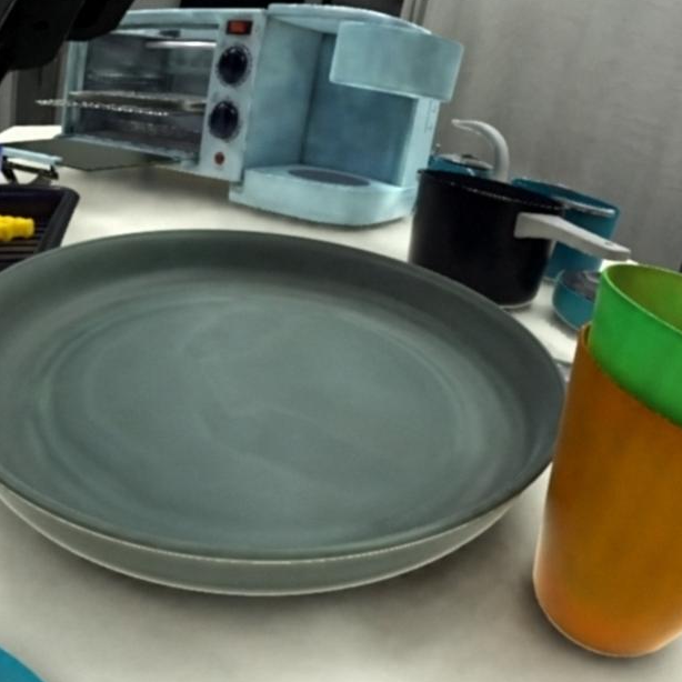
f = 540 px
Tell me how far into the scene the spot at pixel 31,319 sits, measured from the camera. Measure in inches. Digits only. 9.1
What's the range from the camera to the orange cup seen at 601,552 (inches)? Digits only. 4.3
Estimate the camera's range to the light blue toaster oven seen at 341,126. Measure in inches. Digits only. 22.8
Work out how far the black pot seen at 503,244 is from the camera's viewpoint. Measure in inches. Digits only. 13.7
